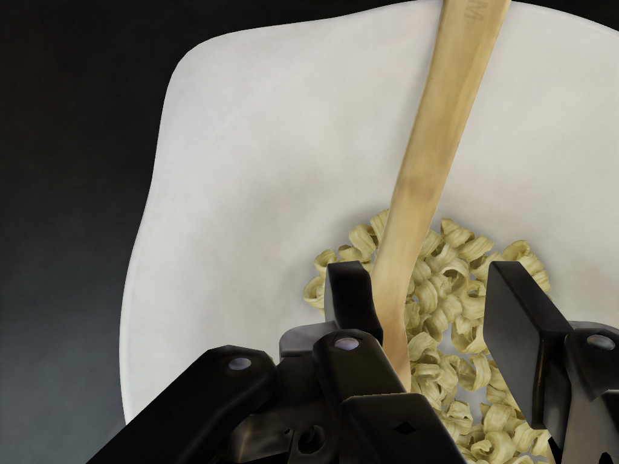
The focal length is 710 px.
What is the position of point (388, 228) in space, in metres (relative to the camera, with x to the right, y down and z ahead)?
(0.036, -0.002, 0.319)

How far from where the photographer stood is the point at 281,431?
11.8cm

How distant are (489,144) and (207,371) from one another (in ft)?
0.937

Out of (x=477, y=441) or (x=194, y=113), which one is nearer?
(x=194, y=113)

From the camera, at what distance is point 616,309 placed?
381mm

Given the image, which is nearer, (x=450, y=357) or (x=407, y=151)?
(x=407, y=151)

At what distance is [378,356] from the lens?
0.118 m

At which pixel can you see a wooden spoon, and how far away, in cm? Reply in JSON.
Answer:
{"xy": [465, 34], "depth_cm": 28.0}

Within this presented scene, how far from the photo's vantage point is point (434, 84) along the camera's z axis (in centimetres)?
29.0

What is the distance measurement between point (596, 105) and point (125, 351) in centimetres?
23.2

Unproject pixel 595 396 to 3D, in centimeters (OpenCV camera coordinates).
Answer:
(4.4, 2.5, 10.9)

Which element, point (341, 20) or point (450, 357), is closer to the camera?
point (341, 20)

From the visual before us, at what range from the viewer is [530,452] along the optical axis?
40.1 centimetres

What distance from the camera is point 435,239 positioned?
410 mm

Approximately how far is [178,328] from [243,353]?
0.187 metres

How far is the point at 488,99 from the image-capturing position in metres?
0.341

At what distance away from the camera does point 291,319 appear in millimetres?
408

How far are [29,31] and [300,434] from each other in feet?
1.283
